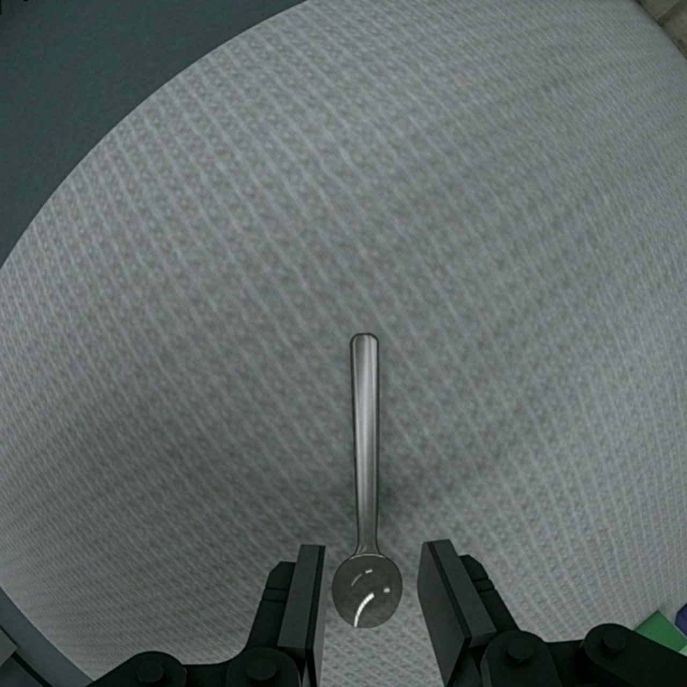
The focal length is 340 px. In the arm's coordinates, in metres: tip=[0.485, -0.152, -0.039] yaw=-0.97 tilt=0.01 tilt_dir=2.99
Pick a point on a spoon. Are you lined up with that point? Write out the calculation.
Spoon: at (360, 585)
Going straight down, the gripper lands at: (367, 503)
Offset right in the image ≈ -0.001 m
Offset up in the image ≈ -0.049 m
Image right, in the arm's axes = (cos(yaw), sin(yaw)) = (cos(-0.97), sin(-0.97)) = (0.565, -0.825)
Image up, in the arm's axes = (-sin(yaw), cos(yaw)) = (0.825, 0.565)
Move = offset right · image right + offset up · image up = -0.001 · (0.565, -0.825) + (-0.049) · (0.825, 0.565) = (-0.041, -0.027) m
New position = tip + move = (0.485, -0.152) + (-0.041, -0.027) = (0.444, -0.179) m
Length of the move = √((-0.041)² + (-0.027)²) = 0.049 m
Lined up (within 0.02 m)? 0.049 ≥ 0.02, so no
